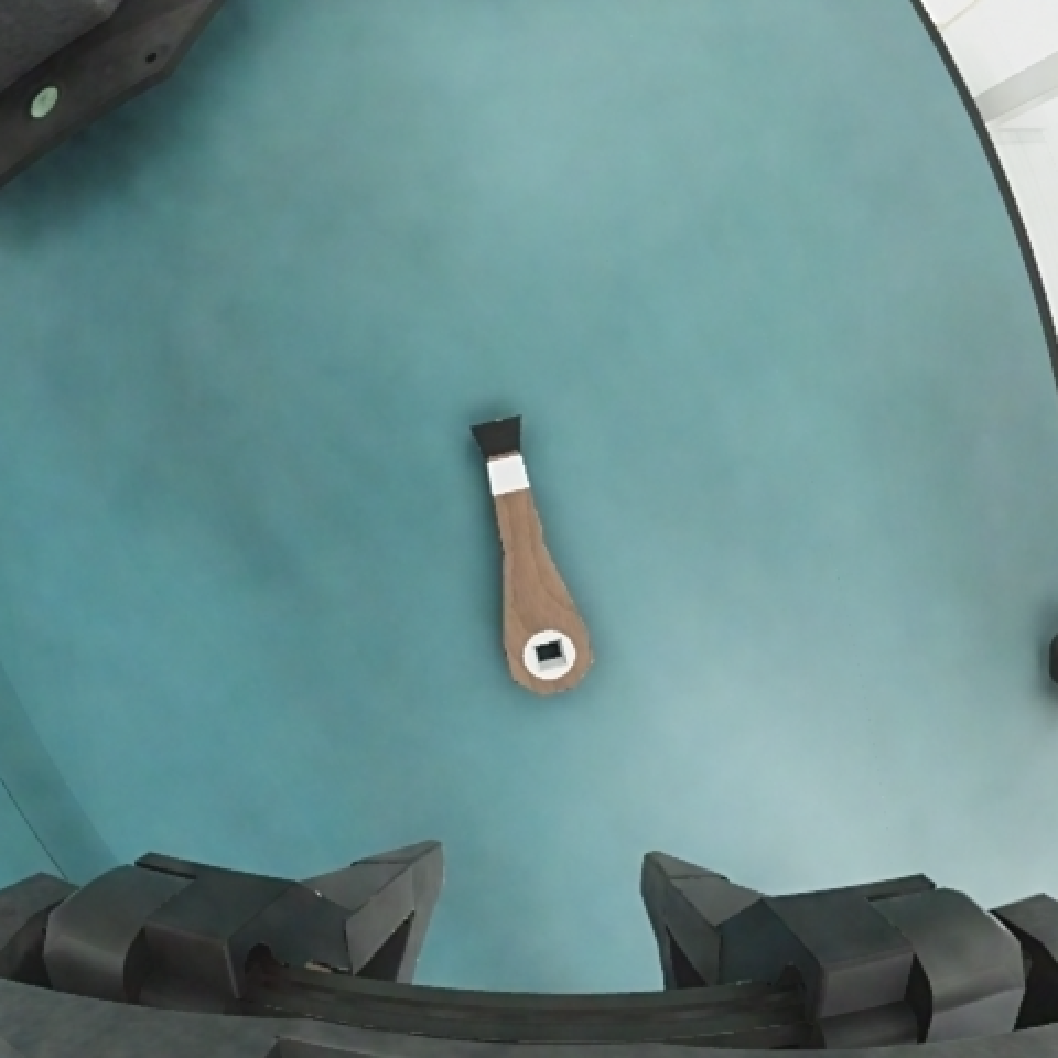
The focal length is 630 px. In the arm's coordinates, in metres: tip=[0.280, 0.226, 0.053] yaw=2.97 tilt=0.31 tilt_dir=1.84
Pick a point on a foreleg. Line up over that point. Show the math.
Foreleg: pixel (525, 585)
Going straight down, the gripper lands at: (524, 755)
Gap right in the picture ≈ 0.001 m
Gap up in the picture ≈ 0.059 m
Picture right, in the arm's axes = (cos(yaw), sin(yaw)) = (cos(2.97), sin(2.97)) = (-0.985, 0.171)
Picture up, in the arm's axes = (-sin(yaw), cos(yaw)) = (-0.171, -0.985)
Move = gap right · picture right + gap up · picture up = 0.001 · (-0.985, 0.171) + 0.059 · (-0.171, -0.985) = (-0.011, -0.058) m
Goal = tip + move = (0.280, 0.226) + (-0.011, -0.058) = (0.269, 0.168) m
Distance to move = √((-0.011)² + (-0.058)²) = 0.059 m
Already lined up (within 0.02 m)? 0.059 ≥ 0.02, so no
